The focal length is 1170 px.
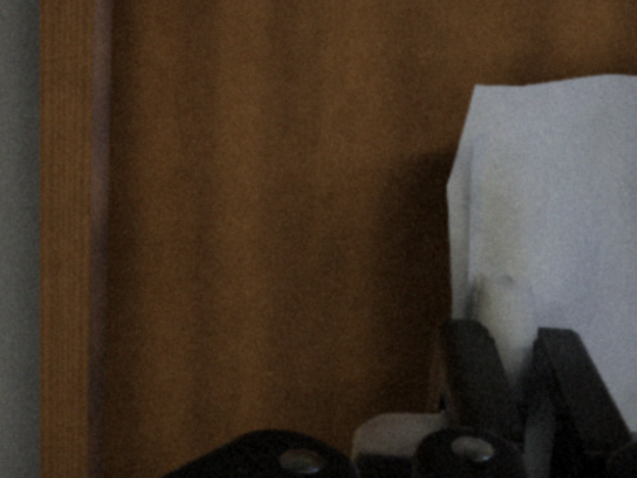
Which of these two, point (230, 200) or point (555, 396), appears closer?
point (555, 396)

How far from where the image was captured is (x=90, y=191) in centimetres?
18.1

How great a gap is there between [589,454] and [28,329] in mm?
118

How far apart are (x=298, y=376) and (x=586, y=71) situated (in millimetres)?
72

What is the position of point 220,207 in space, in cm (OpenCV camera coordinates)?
(-1.7, -0.5, 19.9)

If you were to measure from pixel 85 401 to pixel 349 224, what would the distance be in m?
0.05

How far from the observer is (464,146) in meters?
0.17

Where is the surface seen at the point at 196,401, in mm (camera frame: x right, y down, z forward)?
(-22, 29, 210)

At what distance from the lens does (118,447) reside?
213mm

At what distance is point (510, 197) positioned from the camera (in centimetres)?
16.8

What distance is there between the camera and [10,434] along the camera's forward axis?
22.1cm

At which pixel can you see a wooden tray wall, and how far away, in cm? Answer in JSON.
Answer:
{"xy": [81, 386], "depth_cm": 19.1}

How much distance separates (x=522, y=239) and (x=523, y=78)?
1.46 inches

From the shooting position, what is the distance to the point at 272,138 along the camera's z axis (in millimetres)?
196

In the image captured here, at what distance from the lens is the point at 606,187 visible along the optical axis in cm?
18.3

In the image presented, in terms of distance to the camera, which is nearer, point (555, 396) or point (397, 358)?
point (555, 396)

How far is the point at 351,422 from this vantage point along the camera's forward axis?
0.695ft

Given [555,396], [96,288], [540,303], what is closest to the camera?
[555,396]
